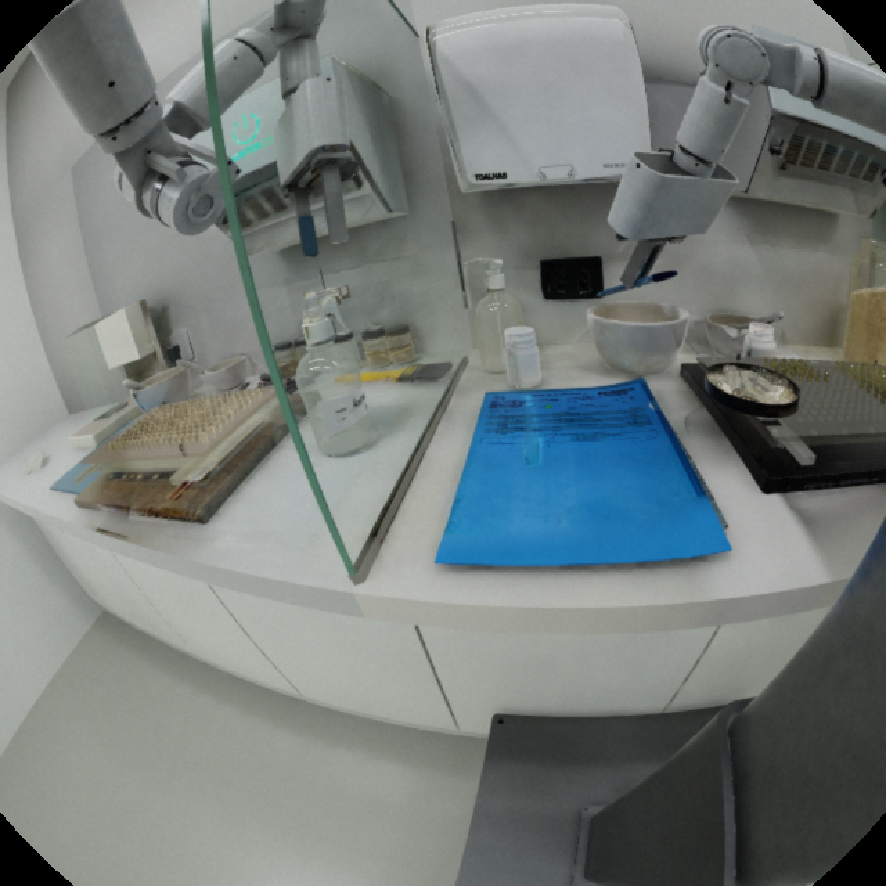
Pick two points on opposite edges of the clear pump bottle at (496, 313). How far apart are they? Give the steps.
Physical size ≈ 7.7 cm
Edges: (474, 318), (521, 309)
Size in pixels = √((521 - 474)² + (318 - 309)²) = 48 px
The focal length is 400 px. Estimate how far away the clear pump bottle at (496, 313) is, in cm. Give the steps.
Distance = focal length · physical size / size in pixels = 400 · 7.7 / 48 = 64.2 cm
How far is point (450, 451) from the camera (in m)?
0.450
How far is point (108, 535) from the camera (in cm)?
39.9
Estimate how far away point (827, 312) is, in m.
0.528
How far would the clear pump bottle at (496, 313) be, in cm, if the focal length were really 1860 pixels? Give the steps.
Distance = focal length · physical size / size in pixels = 1860 · 7.7 / 48 = 298.4 cm
